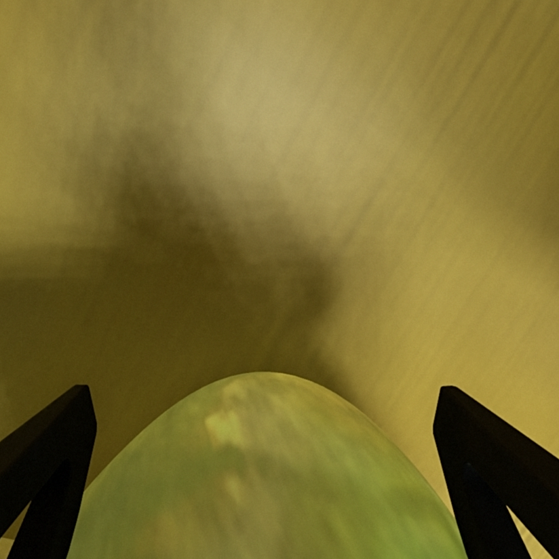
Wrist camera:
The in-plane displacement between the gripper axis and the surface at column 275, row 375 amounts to 0.3 centimeters right and 0.2 centimeters up.
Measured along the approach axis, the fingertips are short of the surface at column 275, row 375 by 0.8 centimeters.
